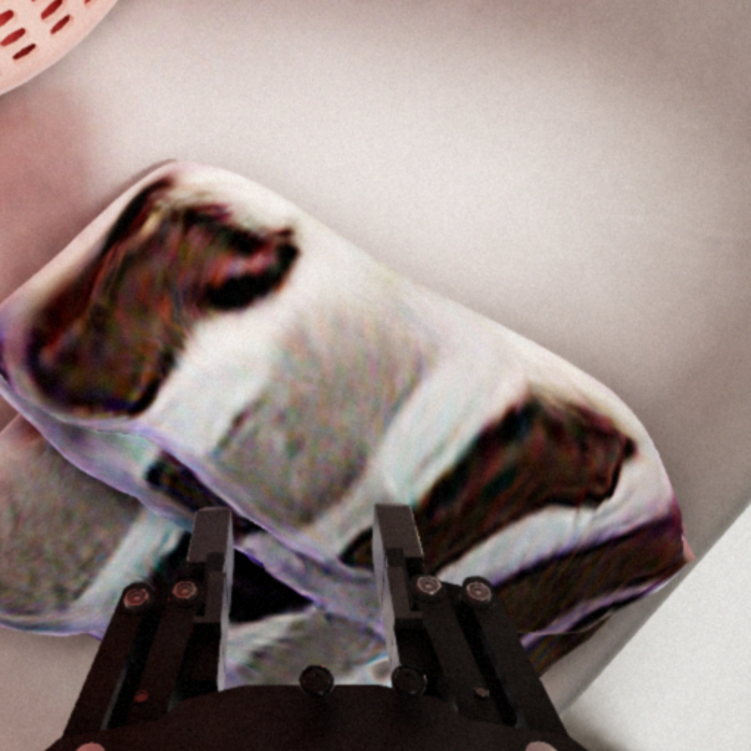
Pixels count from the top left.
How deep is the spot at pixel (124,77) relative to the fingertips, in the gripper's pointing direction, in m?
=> 0.112 meters.
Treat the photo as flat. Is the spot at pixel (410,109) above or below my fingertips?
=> Above.
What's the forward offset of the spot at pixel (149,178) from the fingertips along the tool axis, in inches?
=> 2.9 inches.
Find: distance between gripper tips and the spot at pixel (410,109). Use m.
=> 0.142 meters.
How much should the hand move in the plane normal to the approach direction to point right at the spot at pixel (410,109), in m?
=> Right 0.036 meters and up 0.076 meters.
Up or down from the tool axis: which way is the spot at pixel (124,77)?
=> Up.
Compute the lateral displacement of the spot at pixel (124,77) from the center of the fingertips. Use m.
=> Left 0.055 meters.
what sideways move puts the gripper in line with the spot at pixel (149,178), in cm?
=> Left 4.3 centimeters.
